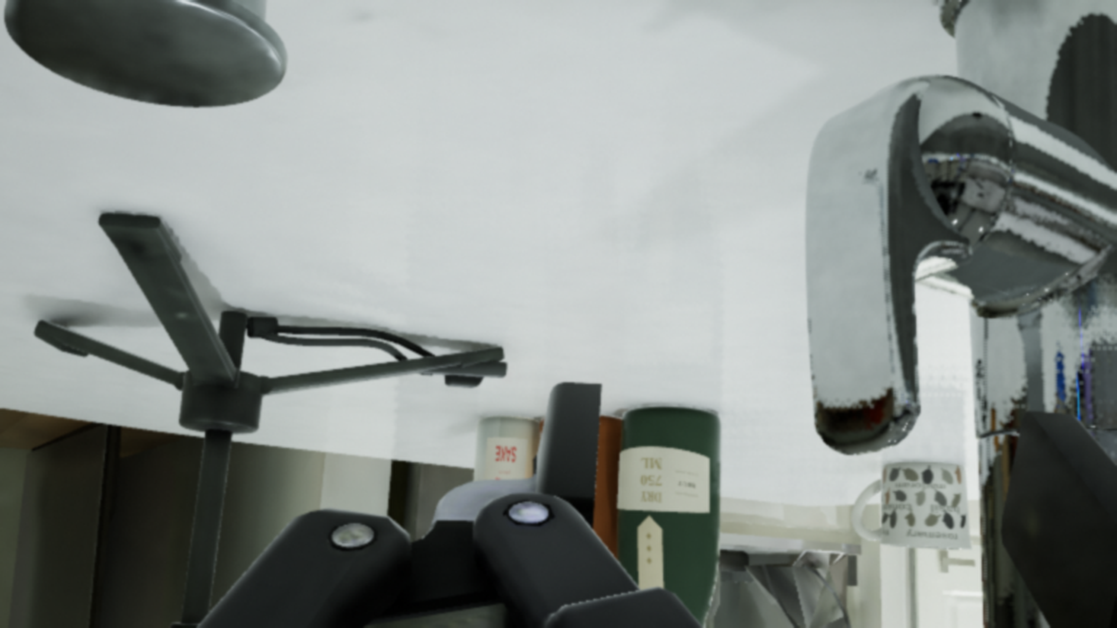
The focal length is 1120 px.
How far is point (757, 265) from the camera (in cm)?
52.7
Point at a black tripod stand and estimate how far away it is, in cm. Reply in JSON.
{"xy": [205, 406], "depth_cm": 63.6}
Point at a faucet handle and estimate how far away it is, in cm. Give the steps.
Pixel: (928, 159)
Opposite edges: (814, 413), (944, 75)
Size in the image = √((944 − 814)² + (413 − 75)²) = 362 px
True size ≈ 7.4 cm
Distance = focal length × true size ÷ size in the image = 1120 × 7.4 ÷ 362 = 22.9 cm
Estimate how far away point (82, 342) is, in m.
0.703
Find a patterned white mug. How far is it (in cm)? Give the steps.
Pixel: (915, 493)
Opposite edges: (854, 505), (968, 505)
Size in the image = 968 − 854 = 114 px
True size ≈ 12.8 cm
Distance = focal length × true size ÷ size in the image = 1120 × 12.8 ÷ 114 = 125.8 cm
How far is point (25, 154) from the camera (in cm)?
43.1
